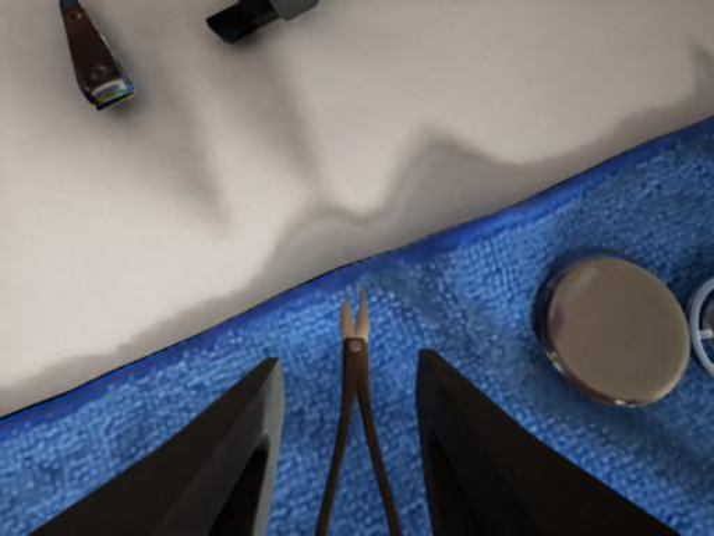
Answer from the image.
Input: Next, the distance between the small black brush at column 264, row 14 and the nail clipper at column 95, row 67. Give it in mm.
Output: 57 millimeters.
Input: If I drew a straight line from the plastic movement ring at column 692, row 321 to the small brown pliers at column 359, row 344, how long would it be (mm)?
Output: 95 millimeters.
Input: What's the straight distance from the surface at column 615, row 480 over to the surface at column 633, row 184 (mm)?
Output: 88 millimeters.
